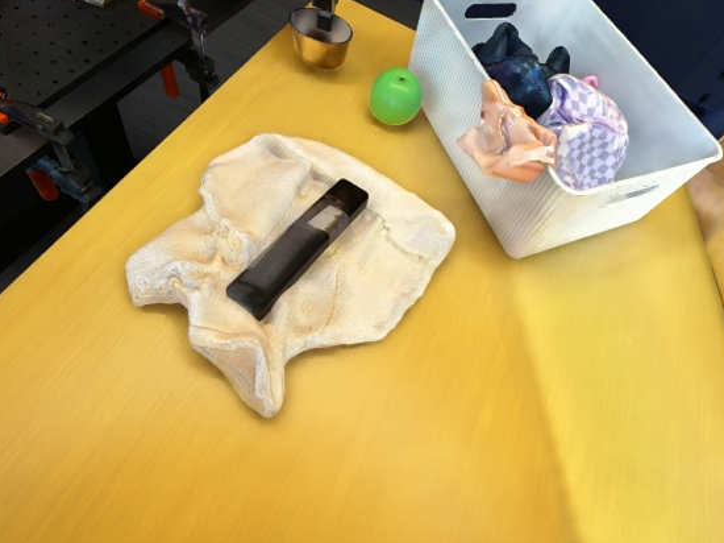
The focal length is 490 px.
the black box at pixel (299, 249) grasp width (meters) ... 0.047
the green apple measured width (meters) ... 0.078
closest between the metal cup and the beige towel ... beige towel
